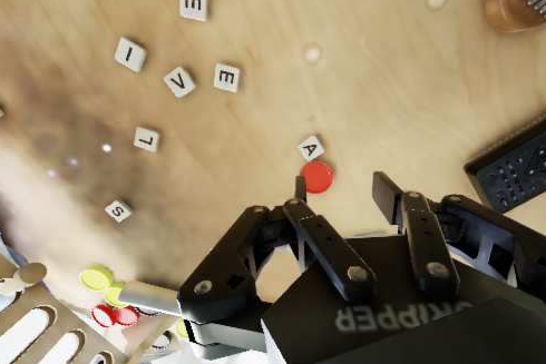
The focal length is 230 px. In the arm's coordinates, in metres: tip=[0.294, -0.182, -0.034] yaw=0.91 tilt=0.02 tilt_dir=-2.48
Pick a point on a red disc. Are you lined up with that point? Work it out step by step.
Red disc: pixel (317, 177)
Where the gripper would land: (330, 162)
Error right in the picture ≈ -0.013 m
Error up in the picture ≈ -0.013 m
Picture right, in the arm's axes = (cos(yaw), sin(yaw)) = (cos(0.91), sin(0.91)) = (0.614, 0.790)
Picture up, in the arm's axes = (-sin(yaw), cos(yaw)) = (-0.790, 0.614)
Move = error right × picture right + error up × picture up = -0.013 × (0.614, 0.790) + (-0.013) × (-0.790, 0.614) = (0.002, -0.018) m
Target = tip + move = (0.294, -0.182) + (0.002, -0.018) = (0.296, -0.200) m
Distance to move = √(0.002² + (-0.018)²) = 0.018 m
Lined up (within 0.02 m)? 0.018 < 0.02, so yes
